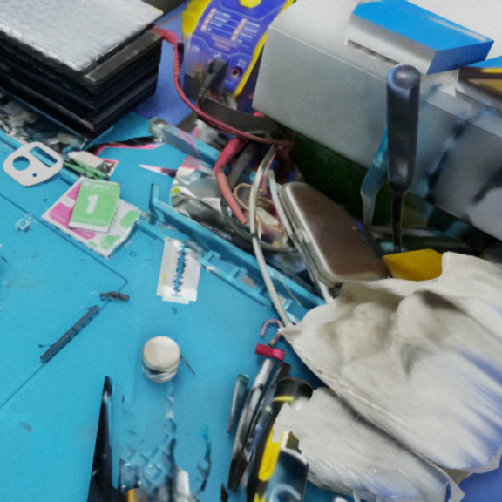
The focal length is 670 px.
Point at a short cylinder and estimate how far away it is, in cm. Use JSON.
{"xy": [157, 354], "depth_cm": 32.8}
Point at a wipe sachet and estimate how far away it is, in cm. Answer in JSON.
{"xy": [85, 215], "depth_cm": 39.6}
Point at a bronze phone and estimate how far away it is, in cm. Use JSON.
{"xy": [322, 240], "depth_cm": 37.2}
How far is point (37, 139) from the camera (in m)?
0.44
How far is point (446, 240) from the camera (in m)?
0.39
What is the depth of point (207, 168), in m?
0.43
